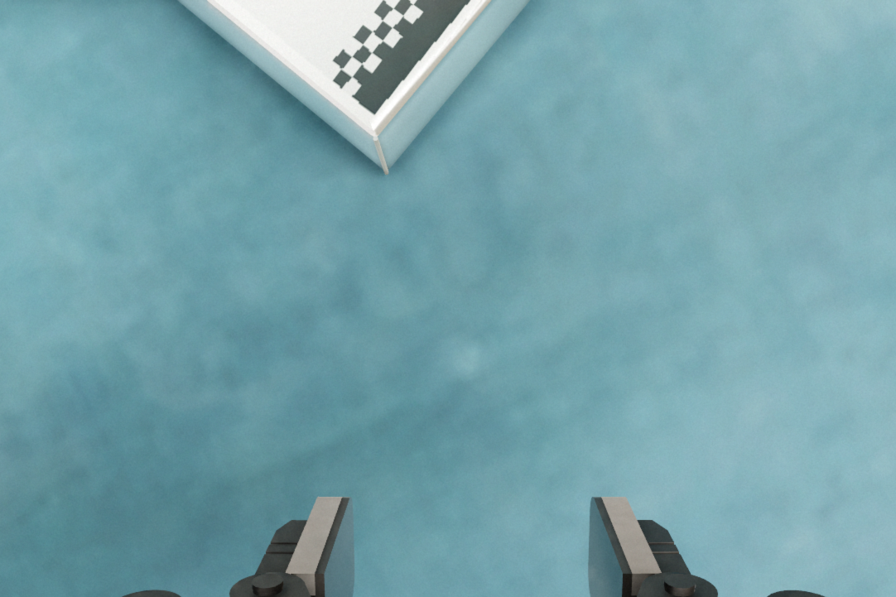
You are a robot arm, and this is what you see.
How much should the claw move across and up or down to aim at the surface at (727, 79)? Answer in a sentence. -> The lateral and vertical move bringing the gripper in line with the surface at (727, 79) is 90 millimetres right and 99 millimetres up.
How far forward is the surface at (180, 400), measured from the fingertips along where the gripper points? Answer in a sentence. -> The forward offset of the surface at (180, 400) from the gripper's fingertips along the tool axis is 132 millimetres.
tool tip to the surface at (231, 503), distance please
Answer in a sentence. -> The Euclidean distance from the gripper fingertips to the surface at (231, 503) is 153 millimetres.
What depth would a depth sensor at the camera report for the surface at (727, 79)? Answer in a sentence. -> Seen from the camera, the surface at (727, 79) lies at a depth of 334 millimetres.
